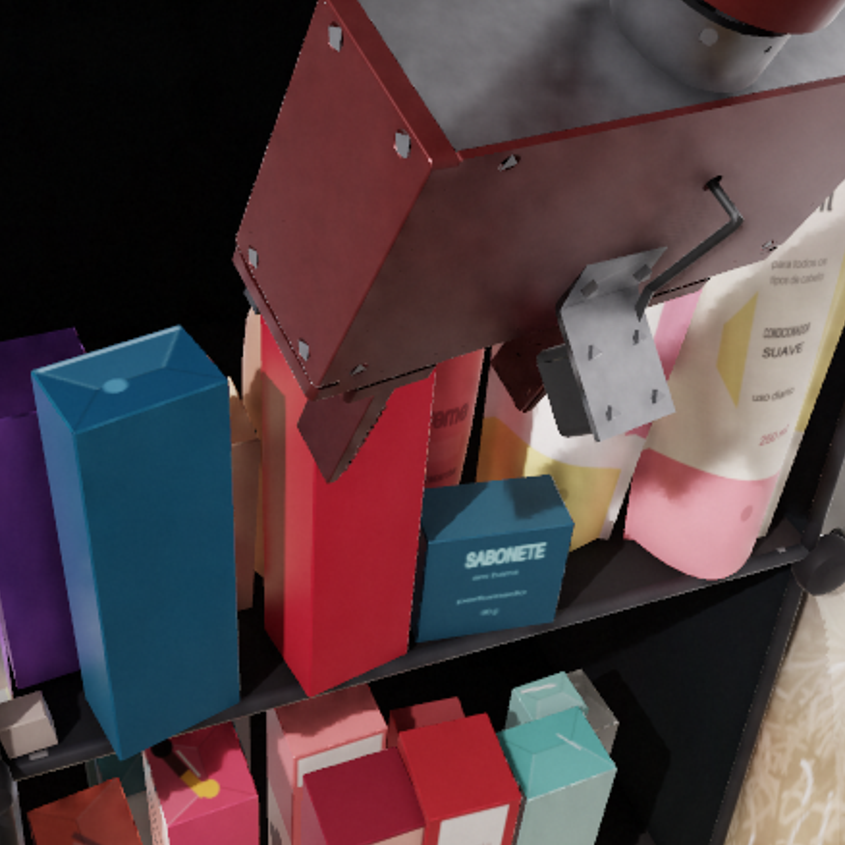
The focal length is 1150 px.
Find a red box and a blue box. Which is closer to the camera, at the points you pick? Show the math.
Red box: pixel (481, 809), depth ≈ 61.7 cm
Blue box: pixel (147, 627), depth ≈ 44.2 cm
Comparison: 44.2 < 61.7
Closer: blue box
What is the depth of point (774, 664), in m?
0.66
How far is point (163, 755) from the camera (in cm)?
62.8
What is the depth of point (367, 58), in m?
0.21
